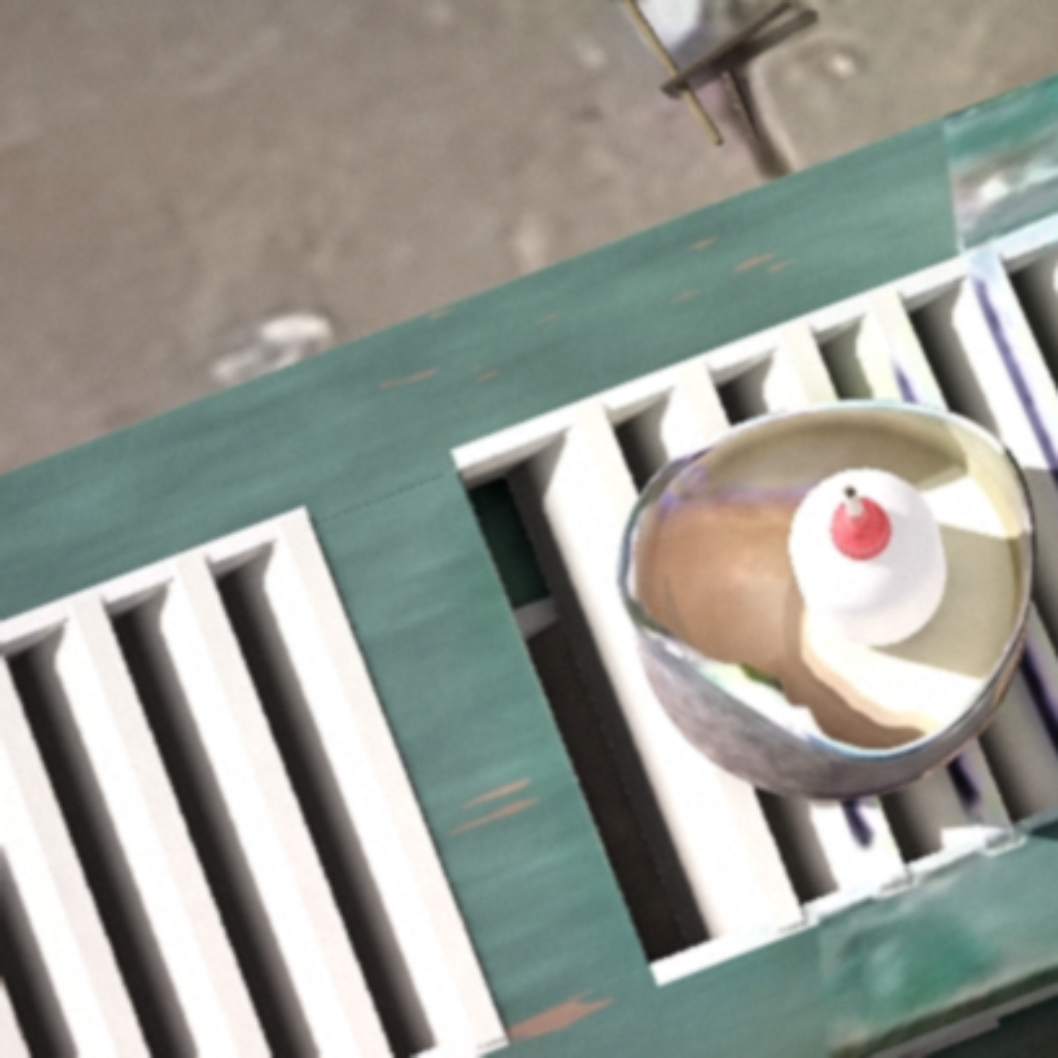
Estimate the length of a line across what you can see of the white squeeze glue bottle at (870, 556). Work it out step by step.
Actual span: about 5.4 cm
Edges: (799, 580), (938, 534)
Span in pixels = sqrt((938 - 799)^2 + (580 - 534)^2) = 146 px
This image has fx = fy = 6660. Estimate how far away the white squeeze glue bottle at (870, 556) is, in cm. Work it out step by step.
Distance = focal length * actual span / span in pixels = 6660 * 5.4 / 146 = 246.3 cm
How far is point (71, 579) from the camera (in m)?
2.54
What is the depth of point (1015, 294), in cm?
259.2
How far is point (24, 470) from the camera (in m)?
2.56
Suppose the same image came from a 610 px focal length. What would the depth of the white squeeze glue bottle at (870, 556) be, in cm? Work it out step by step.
Distance = focal length * actual span / span in pixels = 610 * 5.4 / 146 = 22.6 cm
